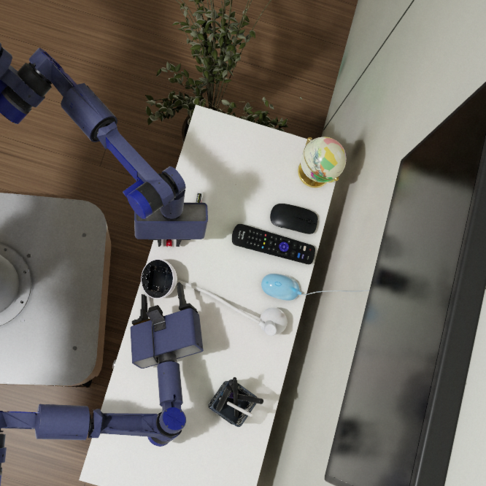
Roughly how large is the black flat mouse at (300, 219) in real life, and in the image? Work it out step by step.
Actual size ≈ 11.2 cm
Opposite edges: (270, 212), (317, 224)
Apparent size = √((317 - 270)² + (224 - 212)²) = 49 px
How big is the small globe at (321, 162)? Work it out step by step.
Actual size ≈ 9.9 cm
Opposite edges: (300, 157), (344, 168)
Apparent size = √((344 - 300)² + (168 - 157)²) = 45 px
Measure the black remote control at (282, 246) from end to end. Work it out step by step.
Actual size ≈ 19.9 cm
Opposite edges: (232, 232), (314, 255)
Apparent size = √((314 - 232)² + (255 - 232)²) = 85 px
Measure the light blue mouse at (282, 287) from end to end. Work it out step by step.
Actual size ≈ 9.4 cm
Opposite edges: (261, 282), (301, 292)
Apparent size = √((301 - 261)² + (292 - 282)²) = 41 px
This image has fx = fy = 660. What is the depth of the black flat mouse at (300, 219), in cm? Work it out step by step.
Distance from the camera = focal length · actual size / apparent size = 660 · 11.2 / 49 = 150.9 cm
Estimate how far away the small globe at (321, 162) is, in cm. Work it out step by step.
Distance from the camera = focal length · actual size / apparent size = 660 · 9.9 / 45 = 145.2 cm
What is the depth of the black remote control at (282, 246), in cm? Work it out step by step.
Distance from the camera = focal length · actual size / apparent size = 660 · 19.9 / 85 = 154.5 cm
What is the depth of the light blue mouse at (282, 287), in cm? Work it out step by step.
Distance from the camera = focal length · actual size / apparent size = 660 · 9.4 / 41 = 151.3 cm
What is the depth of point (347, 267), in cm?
143.7
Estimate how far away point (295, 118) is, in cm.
240.7
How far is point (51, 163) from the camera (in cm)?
229.9
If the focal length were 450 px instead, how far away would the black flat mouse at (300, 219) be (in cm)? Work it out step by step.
Distance from the camera = focal length · actual size / apparent size = 450 · 11.2 / 49 = 102.9 cm
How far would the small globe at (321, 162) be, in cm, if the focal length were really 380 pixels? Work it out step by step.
Distance from the camera = focal length · actual size / apparent size = 380 · 9.9 / 45 = 83.6 cm
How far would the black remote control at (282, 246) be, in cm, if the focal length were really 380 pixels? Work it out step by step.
Distance from the camera = focal length · actual size / apparent size = 380 · 19.9 / 85 = 89.0 cm
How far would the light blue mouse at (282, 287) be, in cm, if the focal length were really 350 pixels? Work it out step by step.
Distance from the camera = focal length · actual size / apparent size = 350 · 9.4 / 41 = 80.2 cm
